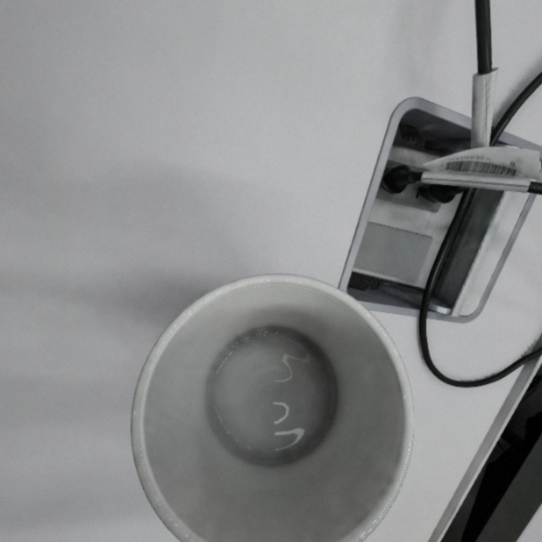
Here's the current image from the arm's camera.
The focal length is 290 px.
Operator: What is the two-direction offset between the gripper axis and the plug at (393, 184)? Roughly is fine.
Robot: Approximately 10 centimetres right and 19 centimetres up.
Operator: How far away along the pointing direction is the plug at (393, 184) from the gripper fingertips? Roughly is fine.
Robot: 12 centimetres forward.
